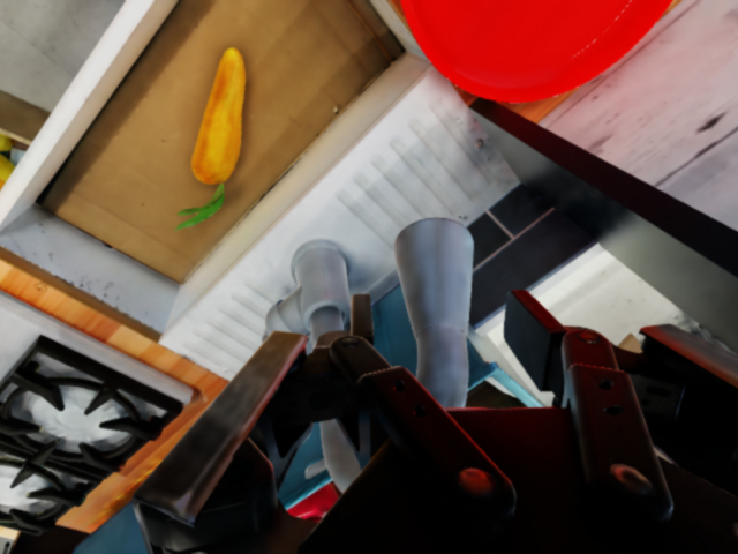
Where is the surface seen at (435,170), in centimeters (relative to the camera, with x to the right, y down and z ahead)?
(5.0, -8.2, 31.7)

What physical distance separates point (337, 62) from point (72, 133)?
0.22 metres

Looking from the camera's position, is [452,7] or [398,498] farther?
[452,7]

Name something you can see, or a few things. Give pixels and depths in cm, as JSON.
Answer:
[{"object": "toy carrot", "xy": [212, 162], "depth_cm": 33.5}, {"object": "grey faucet spout", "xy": [444, 262], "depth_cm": 17.6}]

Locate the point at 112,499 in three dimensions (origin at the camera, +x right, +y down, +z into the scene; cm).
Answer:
(-31.2, 27.0, 47.6)

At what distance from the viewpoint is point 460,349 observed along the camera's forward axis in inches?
6.20

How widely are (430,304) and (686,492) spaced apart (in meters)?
0.10

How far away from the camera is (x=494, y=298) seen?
28.5 cm

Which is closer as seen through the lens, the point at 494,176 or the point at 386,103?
the point at 386,103

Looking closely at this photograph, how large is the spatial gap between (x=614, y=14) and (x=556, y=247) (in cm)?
15.5

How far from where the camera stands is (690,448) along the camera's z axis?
11.0 cm

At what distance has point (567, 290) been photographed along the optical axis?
1210 millimetres

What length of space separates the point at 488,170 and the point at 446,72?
91mm

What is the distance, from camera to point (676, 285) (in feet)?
0.62

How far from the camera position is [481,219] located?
0.34m

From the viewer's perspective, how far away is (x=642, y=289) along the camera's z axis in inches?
49.72

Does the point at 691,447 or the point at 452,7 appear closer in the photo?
the point at 691,447

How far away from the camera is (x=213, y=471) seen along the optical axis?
0.07m
